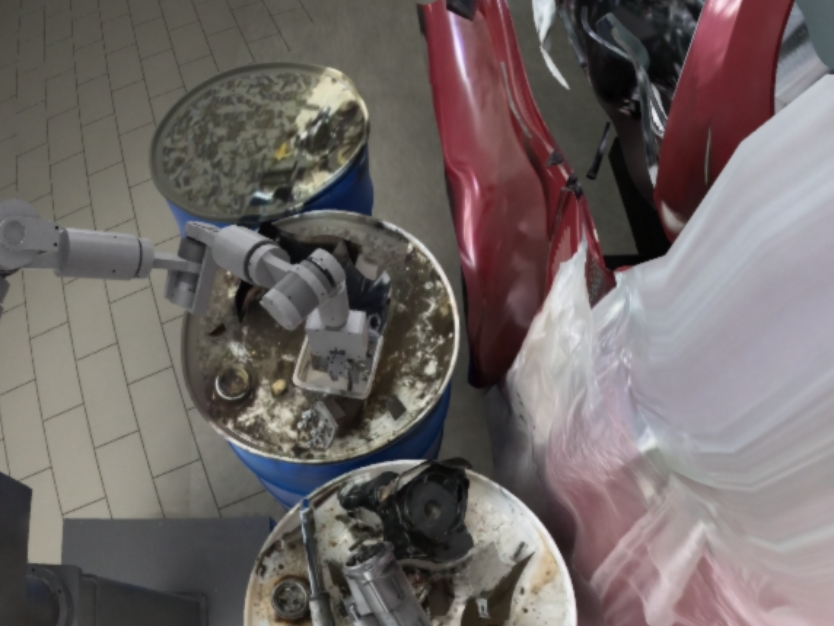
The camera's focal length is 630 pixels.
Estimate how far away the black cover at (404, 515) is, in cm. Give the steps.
Physical size ≈ 15.9 cm
Edges: (404, 471), (406, 563)
Size in the image = √((406 − 404)² + (563 − 471)²) = 92 px
Depth = focal length × physical size / size in the image = 630 × 15.9 / 92 = 108.9 cm
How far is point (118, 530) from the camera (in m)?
1.521
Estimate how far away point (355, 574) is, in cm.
94.0
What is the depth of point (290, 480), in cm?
133.0
